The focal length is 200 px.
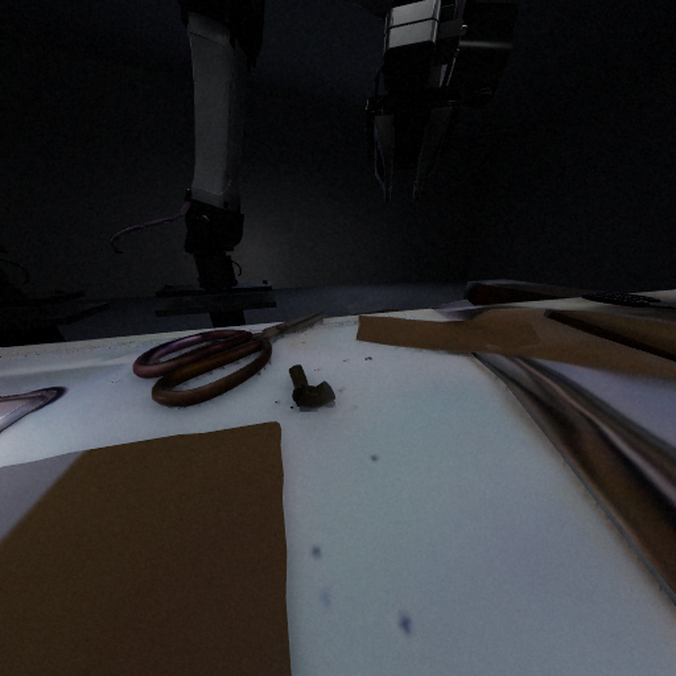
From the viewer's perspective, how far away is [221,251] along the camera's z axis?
14.84 inches

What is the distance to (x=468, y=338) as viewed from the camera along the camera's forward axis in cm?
23.1

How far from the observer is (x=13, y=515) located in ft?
0.27

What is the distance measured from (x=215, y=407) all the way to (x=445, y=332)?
0.26 m

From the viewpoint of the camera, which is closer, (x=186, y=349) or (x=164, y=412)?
(x=164, y=412)

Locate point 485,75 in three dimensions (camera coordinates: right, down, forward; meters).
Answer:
(0.174, -0.310, 0.235)

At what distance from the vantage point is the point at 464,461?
0.11 metres

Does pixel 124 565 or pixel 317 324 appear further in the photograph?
pixel 317 324

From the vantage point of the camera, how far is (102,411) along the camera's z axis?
0.14 meters

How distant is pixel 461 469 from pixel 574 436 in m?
0.07

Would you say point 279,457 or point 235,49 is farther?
point 235,49

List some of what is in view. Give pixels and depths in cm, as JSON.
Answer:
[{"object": "dark bent cylinder", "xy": [318, 398], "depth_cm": 13.5}, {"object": "dark red handled scissors", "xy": [243, 347], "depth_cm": 19.9}, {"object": "brown strip", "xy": [445, 332], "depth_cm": 25.5}]

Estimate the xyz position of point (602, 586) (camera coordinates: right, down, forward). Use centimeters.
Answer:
(8.9, 8.3, 6.7)

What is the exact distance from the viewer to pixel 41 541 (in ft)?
0.24

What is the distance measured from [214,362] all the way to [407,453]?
170 mm

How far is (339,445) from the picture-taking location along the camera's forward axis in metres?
0.11

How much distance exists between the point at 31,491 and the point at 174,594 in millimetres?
92

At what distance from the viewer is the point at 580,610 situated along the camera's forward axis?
6.2cm
